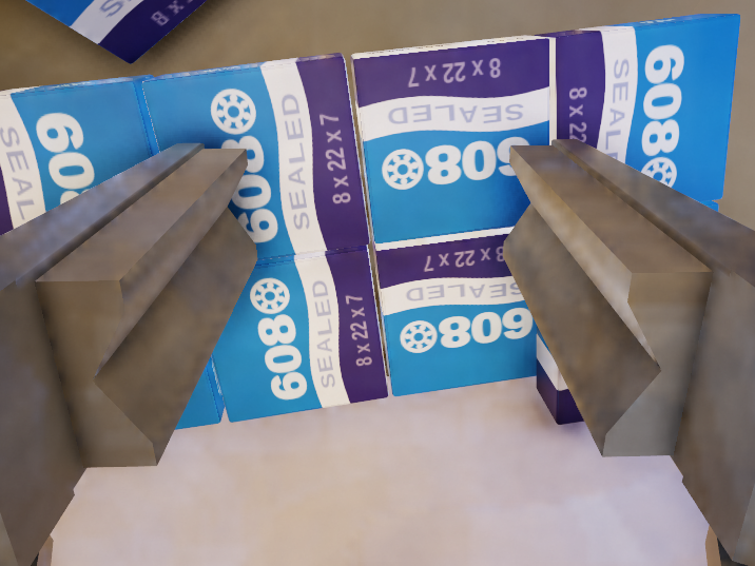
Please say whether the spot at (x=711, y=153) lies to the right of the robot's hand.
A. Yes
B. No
A. Yes
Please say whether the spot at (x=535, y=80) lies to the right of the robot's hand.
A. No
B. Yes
B. Yes
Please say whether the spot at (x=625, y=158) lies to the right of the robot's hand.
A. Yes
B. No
A. Yes
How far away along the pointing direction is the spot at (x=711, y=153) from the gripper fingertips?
0.4 in
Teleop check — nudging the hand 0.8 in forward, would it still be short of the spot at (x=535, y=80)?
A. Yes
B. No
B. No
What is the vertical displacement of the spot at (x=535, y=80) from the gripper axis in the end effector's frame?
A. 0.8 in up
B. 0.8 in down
A. 0.8 in up
